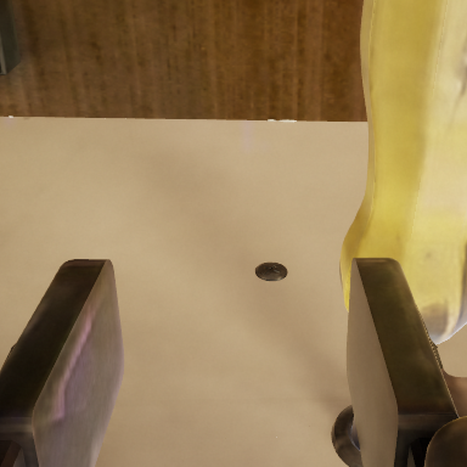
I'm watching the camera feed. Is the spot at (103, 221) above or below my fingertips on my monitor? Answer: Above.
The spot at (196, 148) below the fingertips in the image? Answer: No.
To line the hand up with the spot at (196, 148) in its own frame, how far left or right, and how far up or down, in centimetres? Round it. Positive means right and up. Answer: (-3, -5)
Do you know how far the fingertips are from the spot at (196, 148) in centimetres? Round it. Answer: 27
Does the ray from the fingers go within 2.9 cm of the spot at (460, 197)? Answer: No.
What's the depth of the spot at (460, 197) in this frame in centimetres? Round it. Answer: 13
